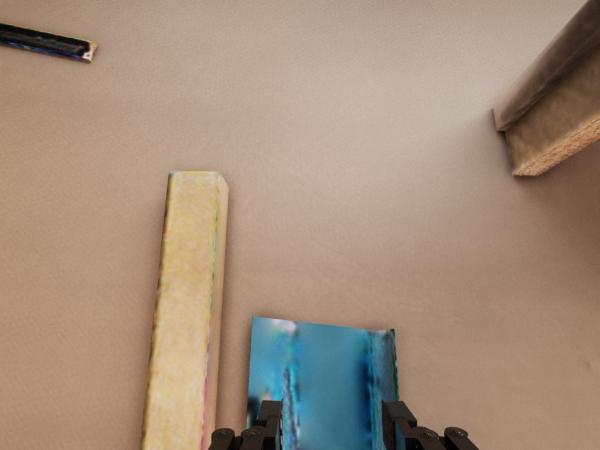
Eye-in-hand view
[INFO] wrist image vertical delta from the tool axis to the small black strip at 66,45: Up by 23.4 cm.
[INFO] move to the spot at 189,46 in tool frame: Left by 10.5 cm, up by 23.6 cm and forward by 12.1 cm.
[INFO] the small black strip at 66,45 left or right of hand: Left.
